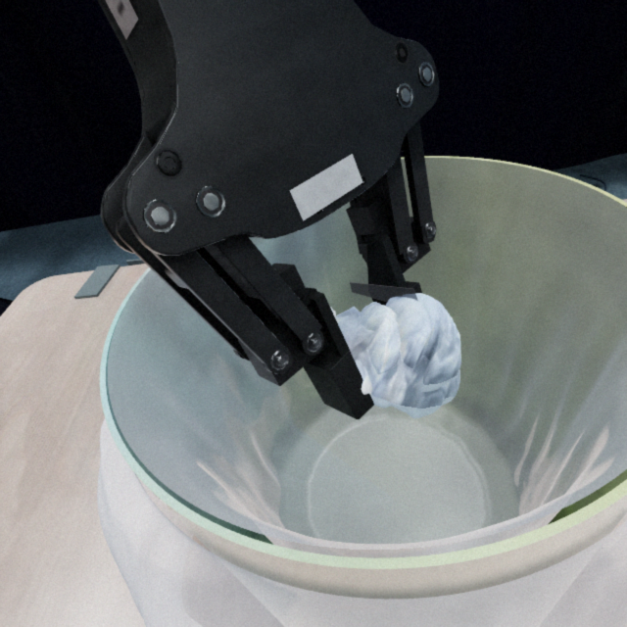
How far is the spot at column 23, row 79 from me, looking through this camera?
Roughly 119.9 cm.
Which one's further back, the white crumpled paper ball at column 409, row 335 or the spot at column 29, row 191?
The spot at column 29, row 191, it's more distant.
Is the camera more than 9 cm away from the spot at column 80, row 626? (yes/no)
Yes
